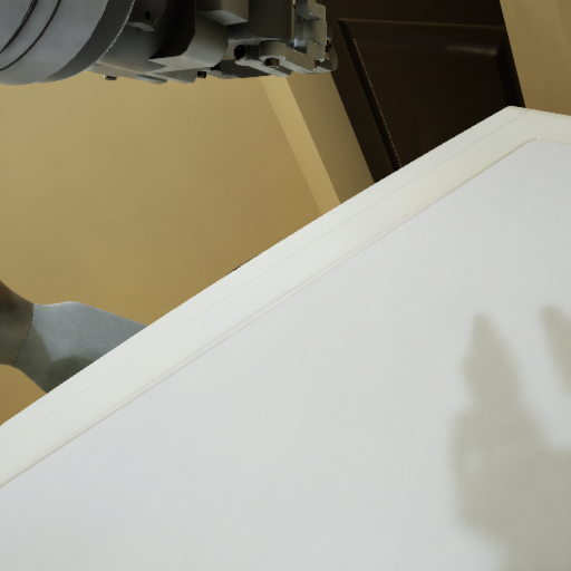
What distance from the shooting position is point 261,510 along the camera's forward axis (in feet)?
1.13

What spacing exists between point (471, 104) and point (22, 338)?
2.616 feet

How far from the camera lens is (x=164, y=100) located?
65.82 inches

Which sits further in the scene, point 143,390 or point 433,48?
point 433,48

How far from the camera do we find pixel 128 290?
71.41 inches

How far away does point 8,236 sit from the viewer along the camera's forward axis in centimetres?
165.0

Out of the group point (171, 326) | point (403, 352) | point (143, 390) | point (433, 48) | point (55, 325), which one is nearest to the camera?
point (403, 352)

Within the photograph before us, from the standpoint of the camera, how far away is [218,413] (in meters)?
0.42

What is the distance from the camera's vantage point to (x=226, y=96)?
1.73 metres

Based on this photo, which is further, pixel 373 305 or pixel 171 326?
pixel 171 326

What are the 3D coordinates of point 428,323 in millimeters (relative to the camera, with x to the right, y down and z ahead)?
(86, 23, 406)

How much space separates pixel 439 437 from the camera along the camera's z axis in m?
0.33

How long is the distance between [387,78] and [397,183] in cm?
84.6

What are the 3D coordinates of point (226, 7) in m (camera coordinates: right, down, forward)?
(-0.019, -0.092, 0.224)

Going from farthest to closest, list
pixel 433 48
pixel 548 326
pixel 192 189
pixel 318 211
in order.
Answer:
pixel 318 211 > pixel 192 189 > pixel 433 48 > pixel 548 326

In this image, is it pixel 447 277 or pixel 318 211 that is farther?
pixel 318 211

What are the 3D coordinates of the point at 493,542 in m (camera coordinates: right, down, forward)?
(0.085, 0.105, 0.278)

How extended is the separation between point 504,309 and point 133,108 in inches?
56.19

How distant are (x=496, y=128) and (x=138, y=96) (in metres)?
1.25

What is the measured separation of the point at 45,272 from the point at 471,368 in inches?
60.11

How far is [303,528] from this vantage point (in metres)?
0.33

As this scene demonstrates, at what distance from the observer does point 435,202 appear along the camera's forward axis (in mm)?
516

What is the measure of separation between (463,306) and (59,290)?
1.50 m
